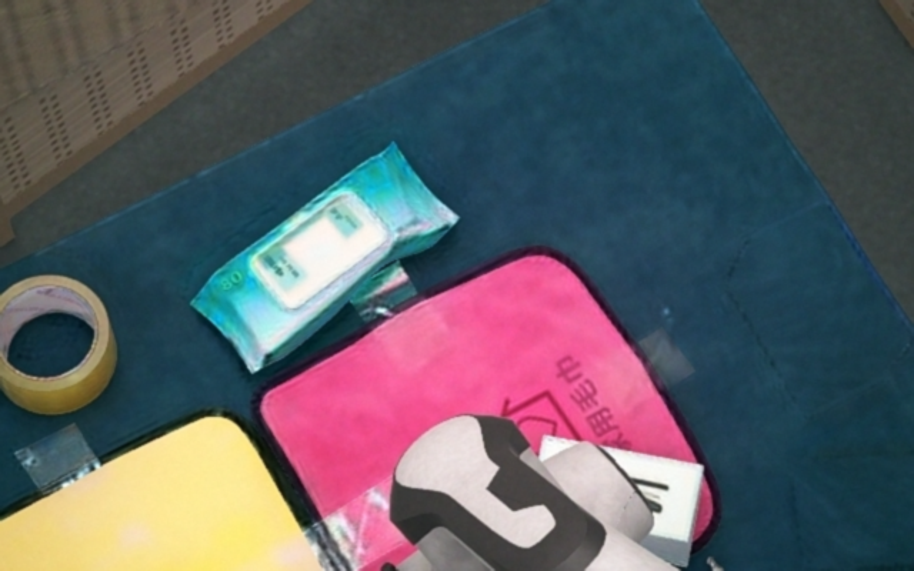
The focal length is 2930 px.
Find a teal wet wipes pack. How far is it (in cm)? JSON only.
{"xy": [303, 280], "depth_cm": 234.5}
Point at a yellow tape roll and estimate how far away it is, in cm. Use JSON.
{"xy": [54, 287], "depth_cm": 233.5}
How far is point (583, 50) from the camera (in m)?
2.475
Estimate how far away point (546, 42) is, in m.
2.478
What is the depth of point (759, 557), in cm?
229.9
